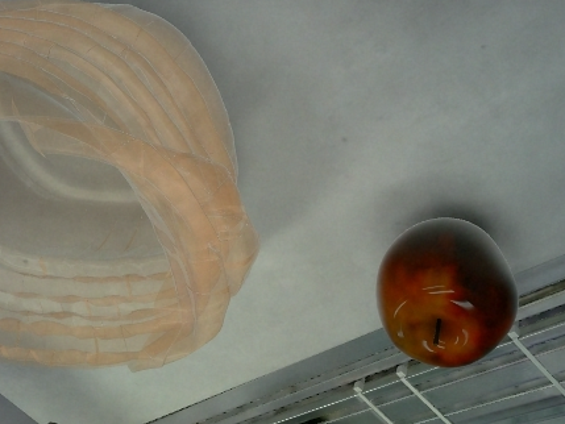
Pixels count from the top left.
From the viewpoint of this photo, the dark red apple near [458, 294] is thirty-one centimetres away.
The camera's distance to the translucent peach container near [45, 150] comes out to twenty-five centimetres.
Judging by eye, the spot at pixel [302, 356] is fifty-one centimetres from the camera.
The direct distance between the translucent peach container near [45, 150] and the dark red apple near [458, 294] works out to twenty centimetres.
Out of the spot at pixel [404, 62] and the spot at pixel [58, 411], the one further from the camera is the spot at pixel [58, 411].
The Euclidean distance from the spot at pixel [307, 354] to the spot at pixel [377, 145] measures twenty-one centimetres.
